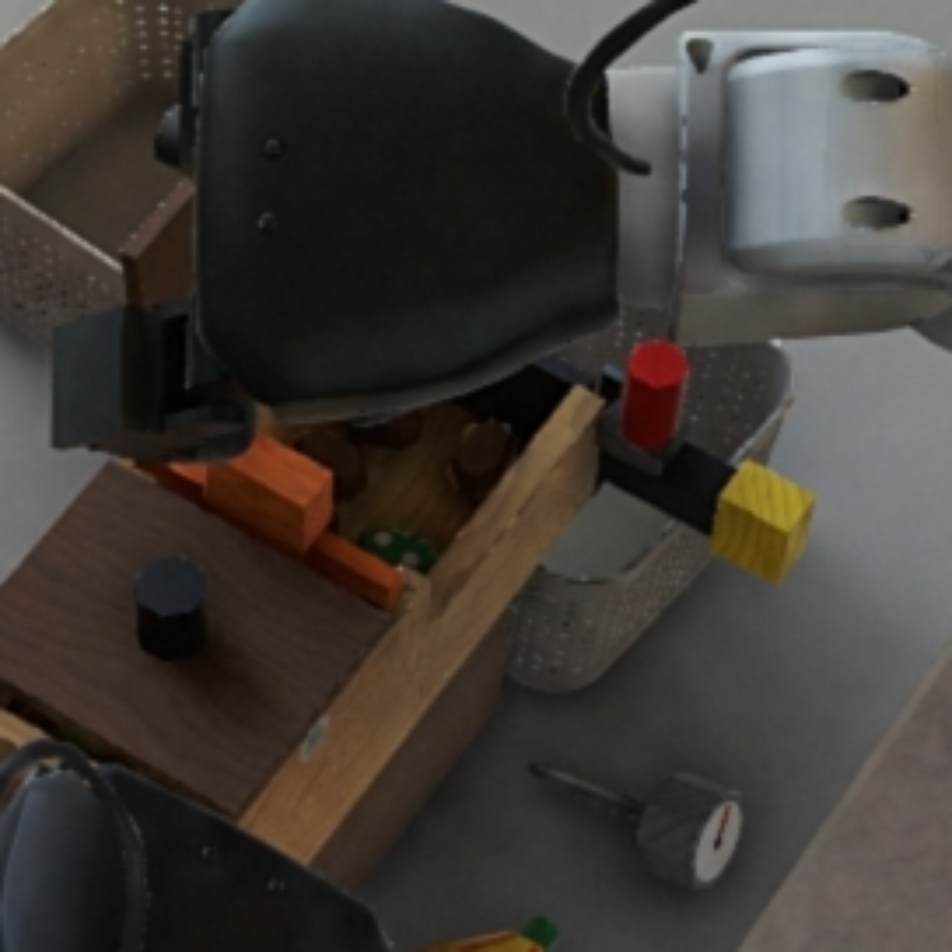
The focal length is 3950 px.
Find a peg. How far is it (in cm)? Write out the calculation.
Position in the image: (652, 400)
Edges: (644, 447), (662, 340)
Span in pixels = √((662 - 644)² + (447 - 340)²) = 109 px
True span ≈ 2.8 cm
Distance from the camera = focal length × true span / span in pixels = 3950 × 2.8 / 109 = 101.5 cm
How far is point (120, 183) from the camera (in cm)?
115.5
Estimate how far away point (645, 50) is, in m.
1.19
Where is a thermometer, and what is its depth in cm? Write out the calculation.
Position in the image: (687, 852)
Edges: (528, 765), (738, 849)
Span in pixels = √((738 - 528)² + (849 - 765)²) = 226 px
True span ≈ 6.1 cm
Distance from the camera = focal length × true span / span in pixels = 3950 × 6.1 / 226 = 106.6 cm
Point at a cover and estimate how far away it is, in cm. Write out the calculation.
Position in the image: (127, 607)
Edges: (21, 563), (314, 727)
Span in pixels = √((314 - 21)² + (727 - 563)²) = 336 px
True span ≈ 8.1 cm
Distance from the camera = focal length × true span / span in pixels = 3950 × 8.1 / 336 = 95.2 cm
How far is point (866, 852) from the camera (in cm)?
191.2
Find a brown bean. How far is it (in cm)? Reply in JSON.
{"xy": [495, 456], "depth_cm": 100.9}
